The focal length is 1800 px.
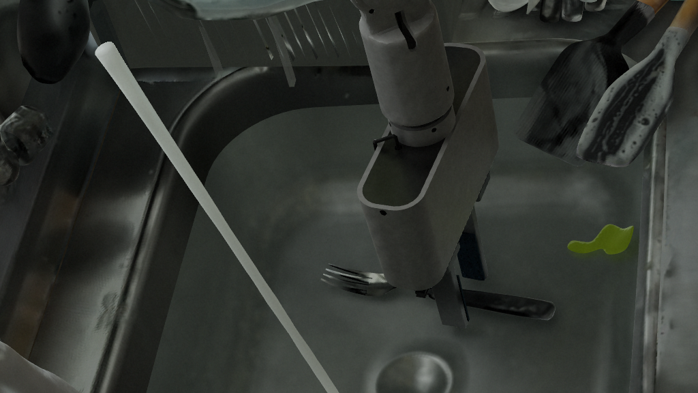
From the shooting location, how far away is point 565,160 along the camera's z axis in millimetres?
1333

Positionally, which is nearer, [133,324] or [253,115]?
[133,324]

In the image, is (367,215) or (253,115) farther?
(253,115)

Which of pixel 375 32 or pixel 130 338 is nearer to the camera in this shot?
pixel 375 32

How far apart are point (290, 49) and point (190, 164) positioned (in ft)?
0.386

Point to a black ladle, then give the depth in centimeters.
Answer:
[54, 42], 129.8 centimeters

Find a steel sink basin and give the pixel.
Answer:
[138,324]

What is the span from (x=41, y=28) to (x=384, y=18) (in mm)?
275

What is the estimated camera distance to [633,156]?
1275 millimetres

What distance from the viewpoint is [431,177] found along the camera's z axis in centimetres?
121.3

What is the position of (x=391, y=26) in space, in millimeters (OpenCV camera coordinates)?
(28, -110, 1170)

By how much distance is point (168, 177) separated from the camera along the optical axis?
1361mm

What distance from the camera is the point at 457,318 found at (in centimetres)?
135.9

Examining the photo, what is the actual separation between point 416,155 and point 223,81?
0.248 m

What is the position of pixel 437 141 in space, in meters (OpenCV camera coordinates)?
(0.061, -0.038, 1.234)

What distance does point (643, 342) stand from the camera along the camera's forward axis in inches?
45.65

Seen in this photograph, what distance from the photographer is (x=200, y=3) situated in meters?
1.312

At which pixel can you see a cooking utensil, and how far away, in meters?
[601,138], 1.291 meters

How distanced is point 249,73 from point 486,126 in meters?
0.221

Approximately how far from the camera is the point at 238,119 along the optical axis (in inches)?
56.55
